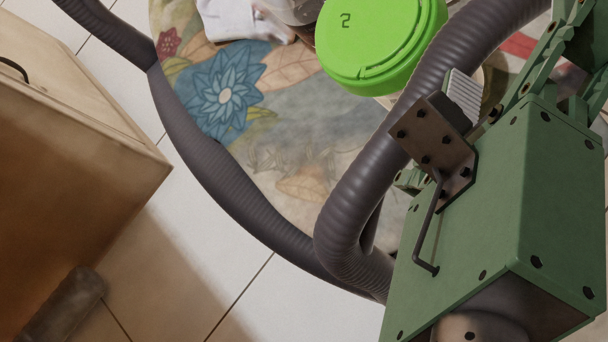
Q1. I'd like the distance from the camera to pixel [189, 211]. No need to be exact.
A1. 157 cm.

Q2. Distance of pixel [468, 114] from the lens? No need to be exact.
A2. 47 cm.

Q3. Pixel [180, 230] — depth? No need to be exact.
A3. 157 cm.

Q4. how far away is pixel [498, 145] from the camera in this shot
No need to be exact.
A4. 34 cm.

